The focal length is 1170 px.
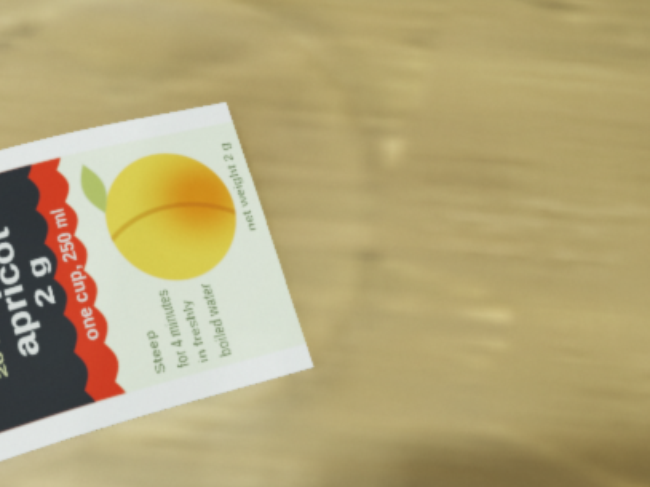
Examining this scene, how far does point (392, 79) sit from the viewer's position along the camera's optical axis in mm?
234

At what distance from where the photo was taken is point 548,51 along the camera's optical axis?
0.783 ft

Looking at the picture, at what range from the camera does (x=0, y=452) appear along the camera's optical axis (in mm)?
201

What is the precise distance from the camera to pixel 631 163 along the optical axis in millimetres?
231

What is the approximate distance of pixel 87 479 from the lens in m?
0.202

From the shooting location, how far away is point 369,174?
0.742 feet

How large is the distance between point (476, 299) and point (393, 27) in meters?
0.059

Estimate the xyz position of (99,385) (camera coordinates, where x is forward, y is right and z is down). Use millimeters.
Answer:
(207, -40, 25)

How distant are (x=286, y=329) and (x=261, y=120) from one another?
43 millimetres

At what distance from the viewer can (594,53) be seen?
239 millimetres

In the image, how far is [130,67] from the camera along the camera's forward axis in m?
0.231

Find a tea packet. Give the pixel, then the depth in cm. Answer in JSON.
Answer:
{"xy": [95, 241], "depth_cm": 21.5}

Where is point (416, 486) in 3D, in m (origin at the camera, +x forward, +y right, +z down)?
(0.206, 0.015, 0.041)
